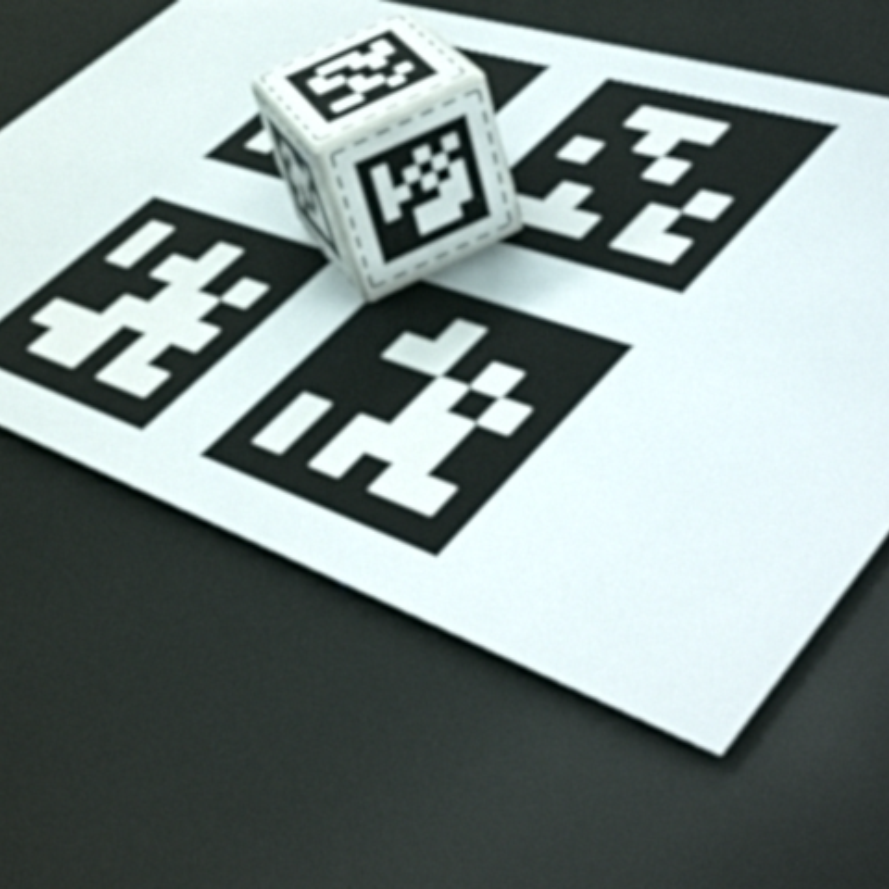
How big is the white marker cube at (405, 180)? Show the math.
True size ≈ 4.1 cm
Opposite edges: (341, 37), (444, 266)
Size in the image = √((444 - 341)² + (266 - 37)²) = 251 px
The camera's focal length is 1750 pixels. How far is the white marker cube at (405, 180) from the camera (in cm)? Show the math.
Distance from the camera = focal length · true size / size in the image = 1750 · 4.1 / 251 = 28.6 cm
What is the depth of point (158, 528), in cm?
25.8
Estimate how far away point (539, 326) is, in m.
0.268
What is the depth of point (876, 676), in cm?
20.9
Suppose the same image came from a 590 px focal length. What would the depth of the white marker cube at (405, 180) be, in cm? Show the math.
Distance from the camera = focal length · true size / size in the image = 590 · 4.1 / 251 = 9.6 cm
